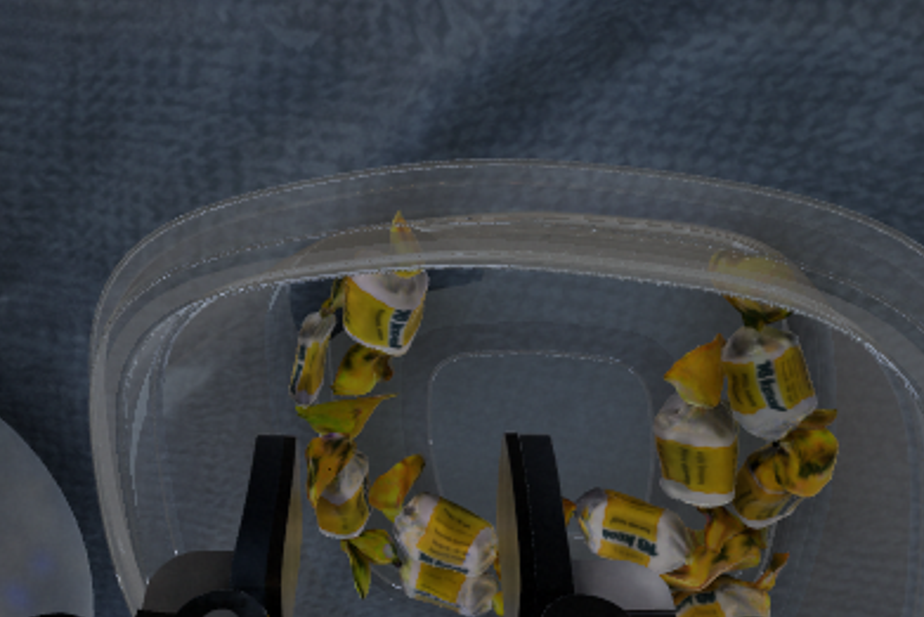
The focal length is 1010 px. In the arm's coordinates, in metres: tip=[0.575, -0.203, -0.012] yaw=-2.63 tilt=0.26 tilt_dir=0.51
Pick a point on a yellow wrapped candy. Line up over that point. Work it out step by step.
Yellow wrapped candy: pixel (376, 322)
Where the gripper would land: (478, 273)
Error right in the picture ≈ -0.020 m
Error up in the picture ≈ -0.006 m
Picture right, in the arm's axes = (cos(yaw), sin(yaw)) = (cos(-2.63), sin(-2.63)) = (-0.872, -0.490)
Picture up, in the arm's axes = (-sin(yaw), cos(yaw)) = (0.490, -0.872)
Move = error right × picture right + error up × picture up = -0.020 × (-0.872, -0.490) + (-0.006) × (0.490, -0.872) = (0.015, 0.015) m
Target = tip + move = (0.575, -0.203) + (0.015, 0.015) = (0.590, -0.188) m
Length of the move = √(0.015² + 0.015²) = 0.021 m
Lined up to begin with (within 0.02 m)? 0.021 ≥ 0.02, so no
